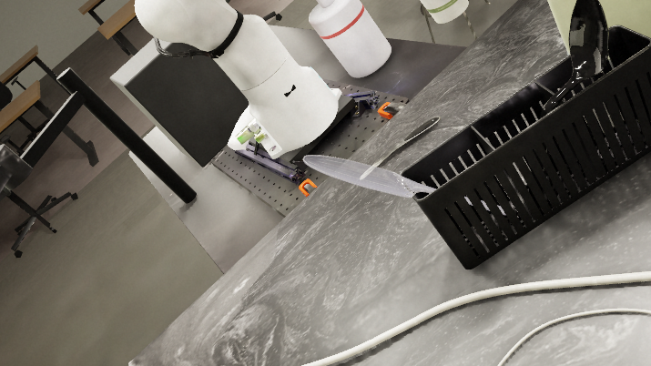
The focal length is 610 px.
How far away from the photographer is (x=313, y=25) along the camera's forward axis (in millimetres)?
1238

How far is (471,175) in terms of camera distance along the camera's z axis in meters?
0.56

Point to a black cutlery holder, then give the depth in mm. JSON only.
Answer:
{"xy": [643, 68], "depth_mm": 539}

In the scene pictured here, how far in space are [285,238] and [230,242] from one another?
0.29 meters

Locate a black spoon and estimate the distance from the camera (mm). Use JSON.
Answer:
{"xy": [585, 35], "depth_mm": 540}

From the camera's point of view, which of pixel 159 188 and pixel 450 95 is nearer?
pixel 450 95

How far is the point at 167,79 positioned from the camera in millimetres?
1342

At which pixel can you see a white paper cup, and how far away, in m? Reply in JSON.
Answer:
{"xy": [449, 9], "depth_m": 1.005}

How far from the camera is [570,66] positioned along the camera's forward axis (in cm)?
58.9

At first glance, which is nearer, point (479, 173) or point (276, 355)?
point (479, 173)

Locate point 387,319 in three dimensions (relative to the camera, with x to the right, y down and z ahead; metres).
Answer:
(0.065, 0.144, 0.642)

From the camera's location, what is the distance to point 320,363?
0.64 metres

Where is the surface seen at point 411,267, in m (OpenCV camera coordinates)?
(0.095, 0.094, 0.675)

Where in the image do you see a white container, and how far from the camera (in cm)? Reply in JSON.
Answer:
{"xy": [345, 23], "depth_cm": 120.7}

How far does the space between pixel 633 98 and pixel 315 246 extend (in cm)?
42.0

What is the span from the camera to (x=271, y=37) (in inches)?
41.22

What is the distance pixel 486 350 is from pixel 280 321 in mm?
279

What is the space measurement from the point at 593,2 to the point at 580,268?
0.762 ft

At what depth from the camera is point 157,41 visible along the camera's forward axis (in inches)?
38.98

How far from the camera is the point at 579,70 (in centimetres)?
54.6

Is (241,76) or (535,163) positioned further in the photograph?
(241,76)

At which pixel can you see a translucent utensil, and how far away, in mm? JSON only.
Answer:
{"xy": [336, 169], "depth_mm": 569}
